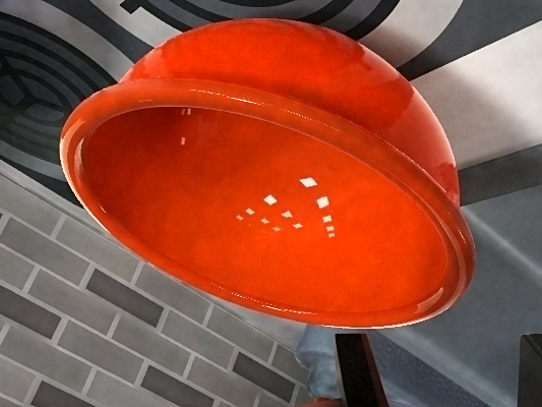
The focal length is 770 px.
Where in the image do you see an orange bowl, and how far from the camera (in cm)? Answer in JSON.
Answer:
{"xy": [259, 159], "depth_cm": 24.5}

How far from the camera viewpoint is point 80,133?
7.15 inches

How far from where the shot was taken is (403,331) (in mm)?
349

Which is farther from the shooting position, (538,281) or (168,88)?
(538,281)

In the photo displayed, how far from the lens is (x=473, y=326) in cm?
37.3

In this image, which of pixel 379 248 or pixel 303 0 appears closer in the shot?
pixel 303 0

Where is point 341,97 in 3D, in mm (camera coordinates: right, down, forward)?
(15, -22, 161)

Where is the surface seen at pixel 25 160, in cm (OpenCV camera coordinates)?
(-10.4, -1.8, 32.6)

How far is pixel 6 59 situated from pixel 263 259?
11.3 centimetres

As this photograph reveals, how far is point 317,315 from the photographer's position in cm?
23.4

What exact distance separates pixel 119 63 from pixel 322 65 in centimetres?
10.2

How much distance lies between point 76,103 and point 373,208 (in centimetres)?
11.5

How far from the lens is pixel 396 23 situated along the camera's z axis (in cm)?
19.4

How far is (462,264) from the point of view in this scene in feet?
0.583

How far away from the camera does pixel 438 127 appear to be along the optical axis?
0.592 feet

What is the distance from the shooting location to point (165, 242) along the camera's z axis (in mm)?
236

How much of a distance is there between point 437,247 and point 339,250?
42 mm

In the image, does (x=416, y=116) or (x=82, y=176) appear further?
(x=82, y=176)
